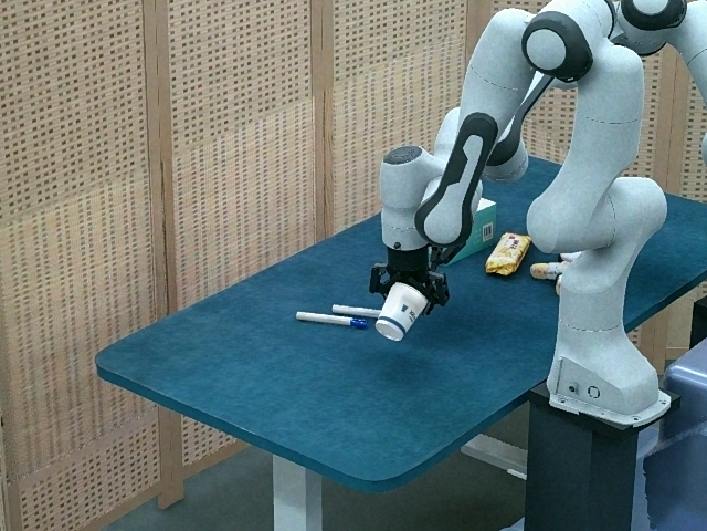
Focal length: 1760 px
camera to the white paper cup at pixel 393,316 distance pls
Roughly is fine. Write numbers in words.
three hundred nineteen centimetres

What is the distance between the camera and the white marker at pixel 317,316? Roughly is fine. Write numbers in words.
three hundred forty centimetres

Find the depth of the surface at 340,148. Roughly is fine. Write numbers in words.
four hundred twenty-two centimetres

